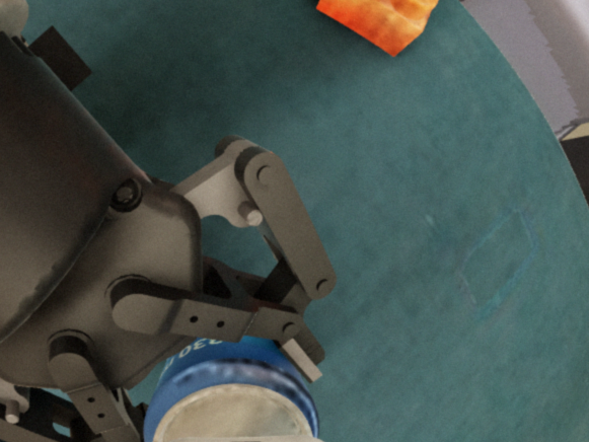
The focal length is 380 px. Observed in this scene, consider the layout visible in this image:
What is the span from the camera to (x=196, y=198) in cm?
10.0

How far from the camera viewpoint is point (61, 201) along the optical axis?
0.060 metres

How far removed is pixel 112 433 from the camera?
110mm

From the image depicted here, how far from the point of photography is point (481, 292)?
25.5 cm

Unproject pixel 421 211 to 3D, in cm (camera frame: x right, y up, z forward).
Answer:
(8.5, 0.7, 24.3)

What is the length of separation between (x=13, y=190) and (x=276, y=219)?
7.0 cm

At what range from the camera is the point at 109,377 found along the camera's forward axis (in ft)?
0.332

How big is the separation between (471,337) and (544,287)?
0.088 metres

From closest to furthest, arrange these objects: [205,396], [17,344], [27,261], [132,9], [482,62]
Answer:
[27,261] → [17,344] → [205,396] → [132,9] → [482,62]

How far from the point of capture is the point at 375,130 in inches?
9.27

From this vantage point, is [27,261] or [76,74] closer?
[27,261]

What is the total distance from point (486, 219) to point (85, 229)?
0.864ft

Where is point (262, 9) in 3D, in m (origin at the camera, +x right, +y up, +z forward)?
(-0.015, 0.138, 0.220)

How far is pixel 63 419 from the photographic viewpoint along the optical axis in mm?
119

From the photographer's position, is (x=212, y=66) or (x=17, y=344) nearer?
(x=17, y=344)

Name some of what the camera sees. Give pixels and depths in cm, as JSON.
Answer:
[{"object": "orange block", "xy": [397, 19], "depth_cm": 19.9}]

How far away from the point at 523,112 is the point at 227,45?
235 millimetres

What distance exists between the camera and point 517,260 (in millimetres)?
263
